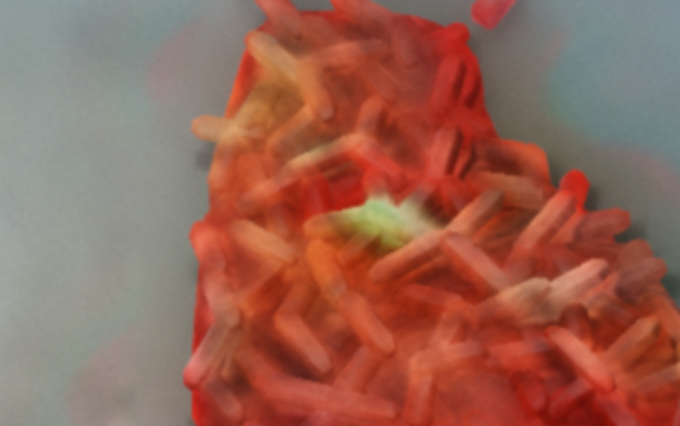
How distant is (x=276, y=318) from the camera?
0.557 metres

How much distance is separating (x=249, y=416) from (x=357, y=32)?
0.055 m

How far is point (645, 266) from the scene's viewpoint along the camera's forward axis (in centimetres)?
55.9

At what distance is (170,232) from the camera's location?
1.896ft

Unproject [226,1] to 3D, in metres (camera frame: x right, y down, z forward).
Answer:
(-0.013, -0.025, 0.597)

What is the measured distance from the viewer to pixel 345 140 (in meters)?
0.573

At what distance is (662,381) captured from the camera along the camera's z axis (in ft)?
1.802

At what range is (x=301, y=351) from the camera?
21.79 inches

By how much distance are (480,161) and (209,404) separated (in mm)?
44

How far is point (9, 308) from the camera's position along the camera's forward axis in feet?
1.882

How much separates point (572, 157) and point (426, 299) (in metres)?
0.035

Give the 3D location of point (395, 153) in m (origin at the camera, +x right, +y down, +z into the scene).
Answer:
(0.006, -0.007, 0.576)

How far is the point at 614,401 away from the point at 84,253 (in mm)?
69

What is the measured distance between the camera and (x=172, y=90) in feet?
1.935

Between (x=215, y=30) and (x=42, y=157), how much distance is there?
26 millimetres

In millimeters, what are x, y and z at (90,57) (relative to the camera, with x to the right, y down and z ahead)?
(-29, -18, 594)

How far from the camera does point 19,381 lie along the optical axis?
56.8 cm

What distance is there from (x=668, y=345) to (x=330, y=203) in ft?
0.142
